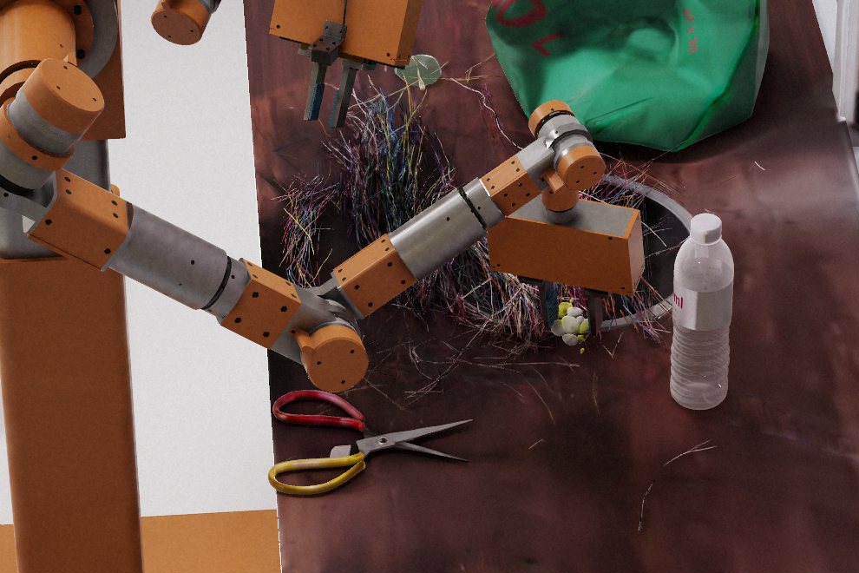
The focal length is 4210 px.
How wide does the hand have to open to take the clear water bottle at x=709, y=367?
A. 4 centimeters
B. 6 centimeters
B. 6 centimeters
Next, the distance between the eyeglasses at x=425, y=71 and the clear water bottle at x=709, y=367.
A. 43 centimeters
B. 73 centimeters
B. 73 centimeters
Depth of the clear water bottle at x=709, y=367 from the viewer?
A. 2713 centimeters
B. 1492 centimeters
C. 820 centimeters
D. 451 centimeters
D. 451 centimeters
